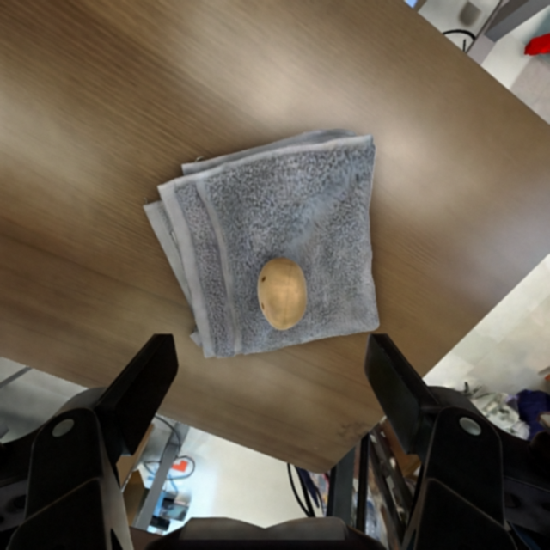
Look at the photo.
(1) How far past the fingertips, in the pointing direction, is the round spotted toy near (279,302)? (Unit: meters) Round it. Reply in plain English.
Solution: Ignoring sideways offset, the round spotted toy near (279,302) is ahead of the fingertips along the tool axis by 0.03 m.
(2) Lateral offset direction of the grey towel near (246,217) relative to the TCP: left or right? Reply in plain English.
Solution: Horizontally, the grey towel near (246,217) is offset from the gripper to the left.
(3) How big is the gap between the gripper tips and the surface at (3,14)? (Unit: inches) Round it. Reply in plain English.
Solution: The separation between the fingertips and the surface at (3,14) measures 11 in.
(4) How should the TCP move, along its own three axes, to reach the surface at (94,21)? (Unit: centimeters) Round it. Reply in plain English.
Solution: Measured from the fingertips in the end effector's frame, the surface at (94,21) lies 12 cm left, 18 cm up and 11 cm forward.
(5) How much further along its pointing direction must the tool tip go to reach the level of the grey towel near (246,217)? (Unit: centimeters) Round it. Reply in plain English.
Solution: The along-axis distance from the fingertips to the grey towel near (246,217) works out to 7 cm.
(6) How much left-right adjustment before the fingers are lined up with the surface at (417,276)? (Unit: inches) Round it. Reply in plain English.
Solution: Measured sideways from the fingers, the position of the surface at (417,276) is 5 in right.
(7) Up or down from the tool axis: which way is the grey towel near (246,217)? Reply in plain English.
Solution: For pointing at the grey towel near (246,217), the required vertical shift in the tool frame is up.
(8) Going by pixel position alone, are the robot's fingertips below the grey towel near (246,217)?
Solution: Yes.
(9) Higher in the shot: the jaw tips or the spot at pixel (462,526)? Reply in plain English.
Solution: The jaw tips are higher in the shot.
